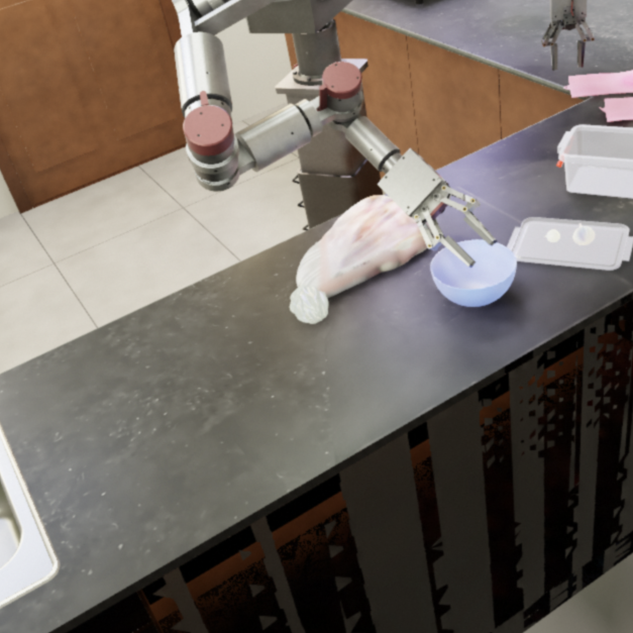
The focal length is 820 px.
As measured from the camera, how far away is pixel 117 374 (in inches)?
58.93

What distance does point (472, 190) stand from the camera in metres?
1.781

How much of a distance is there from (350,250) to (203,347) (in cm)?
34.2

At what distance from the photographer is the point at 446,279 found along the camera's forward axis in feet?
4.963

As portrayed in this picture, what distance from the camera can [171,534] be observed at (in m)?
1.188

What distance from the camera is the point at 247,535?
2025 millimetres

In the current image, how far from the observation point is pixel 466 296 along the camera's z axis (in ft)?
4.629

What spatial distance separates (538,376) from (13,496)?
878mm

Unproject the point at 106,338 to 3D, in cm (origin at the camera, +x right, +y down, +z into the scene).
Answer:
(-40.2, 4.2, 158.7)

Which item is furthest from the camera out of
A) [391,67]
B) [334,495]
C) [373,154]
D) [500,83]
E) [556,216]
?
[391,67]

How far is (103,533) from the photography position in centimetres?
121.2

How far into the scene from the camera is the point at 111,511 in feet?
4.077

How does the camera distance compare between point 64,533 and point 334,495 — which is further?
point 334,495

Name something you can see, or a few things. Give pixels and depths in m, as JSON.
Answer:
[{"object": "clear plastic box", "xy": [591, 167], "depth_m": 1.643}]

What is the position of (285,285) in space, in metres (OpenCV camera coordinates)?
(-0.061, -0.062, 1.624)

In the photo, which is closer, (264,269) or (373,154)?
(373,154)

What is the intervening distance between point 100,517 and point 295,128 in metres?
0.683

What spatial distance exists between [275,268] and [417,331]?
372mm
